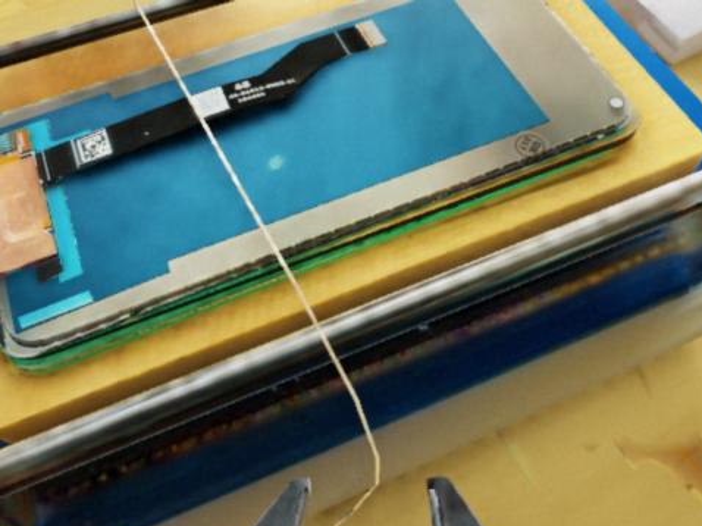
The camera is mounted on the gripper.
measured fingertip distance to point 165,12 (meters) ... 0.158
fingertip proximity point 392,37 or point 351,191 ... point 351,191
